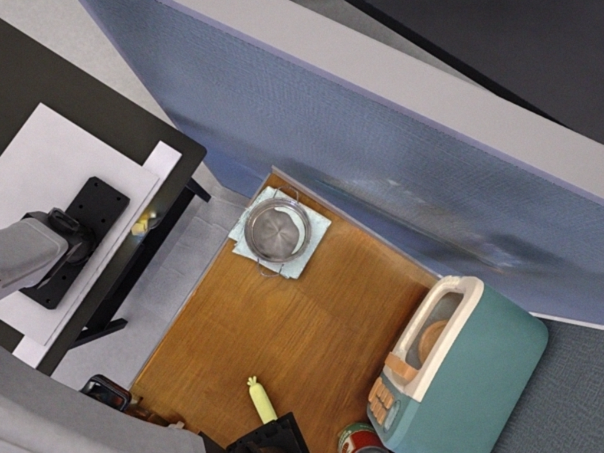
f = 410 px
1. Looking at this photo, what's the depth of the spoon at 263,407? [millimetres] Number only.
597
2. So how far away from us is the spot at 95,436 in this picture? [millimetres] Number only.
241
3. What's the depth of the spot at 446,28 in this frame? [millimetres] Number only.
631
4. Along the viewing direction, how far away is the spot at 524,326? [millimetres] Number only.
492
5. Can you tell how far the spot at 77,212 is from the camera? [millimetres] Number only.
616
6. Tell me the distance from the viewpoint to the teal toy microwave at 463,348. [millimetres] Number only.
485
